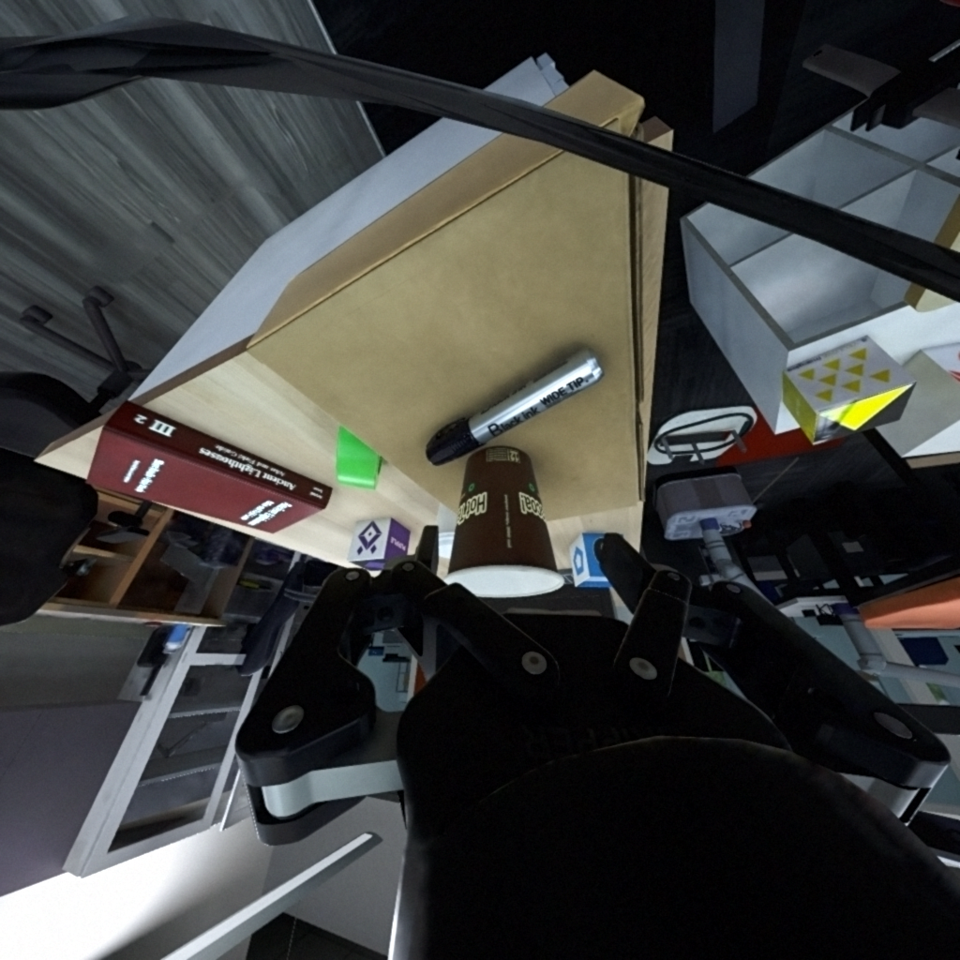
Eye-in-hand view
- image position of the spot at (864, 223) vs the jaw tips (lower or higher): higher
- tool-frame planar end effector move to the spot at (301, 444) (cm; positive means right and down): -25, -1
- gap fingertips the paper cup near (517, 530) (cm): 3
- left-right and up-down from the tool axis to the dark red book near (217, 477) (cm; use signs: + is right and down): -36, 3
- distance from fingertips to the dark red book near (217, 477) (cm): 43
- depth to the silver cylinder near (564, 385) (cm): 17
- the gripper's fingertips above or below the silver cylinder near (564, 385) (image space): below
